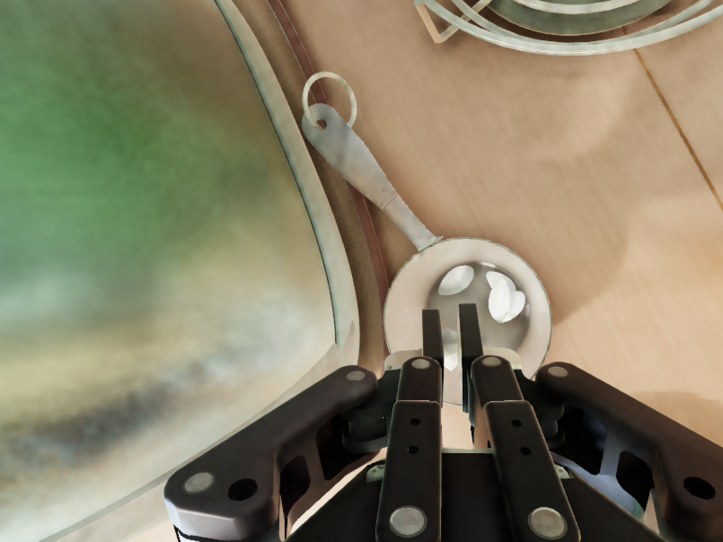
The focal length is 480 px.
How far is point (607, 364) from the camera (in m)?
0.218
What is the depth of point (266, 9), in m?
0.250
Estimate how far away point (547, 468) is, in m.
0.099
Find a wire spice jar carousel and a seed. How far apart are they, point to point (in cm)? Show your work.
Wire spice jar carousel: pixel (589, 21), depth ≈ 20.5 cm
Seed: pixel (502, 289), depth ≈ 21.8 cm
Difference across the image ≈ 12.0 cm
Depth difference = 21.8 - 20.5 = 1.3 cm
Straight-line distance = √(difference across the image² + depth difference²) = √(12.0² + 1.3²) = 12.1 cm
